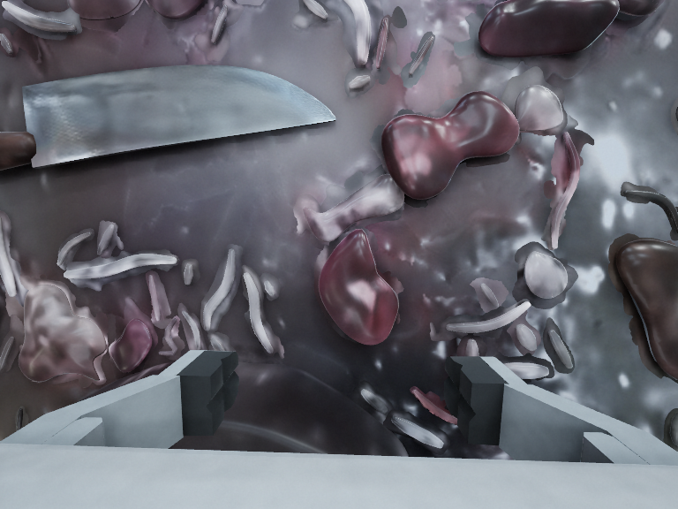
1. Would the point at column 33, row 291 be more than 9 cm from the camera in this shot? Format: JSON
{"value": true}
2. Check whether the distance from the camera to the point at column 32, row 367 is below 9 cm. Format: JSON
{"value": false}
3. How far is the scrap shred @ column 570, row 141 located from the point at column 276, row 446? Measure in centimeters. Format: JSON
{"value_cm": 24.3}
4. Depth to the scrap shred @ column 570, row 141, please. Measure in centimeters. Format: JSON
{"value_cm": 15.6}
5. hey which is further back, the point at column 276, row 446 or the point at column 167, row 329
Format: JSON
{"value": "point at column 167, row 329"}
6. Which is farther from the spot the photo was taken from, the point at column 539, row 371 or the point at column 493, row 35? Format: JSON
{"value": "point at column 539, row 371"}
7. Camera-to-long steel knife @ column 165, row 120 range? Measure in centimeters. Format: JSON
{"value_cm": 16.1}
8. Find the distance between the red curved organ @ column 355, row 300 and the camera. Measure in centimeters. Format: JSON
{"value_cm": 16.1}
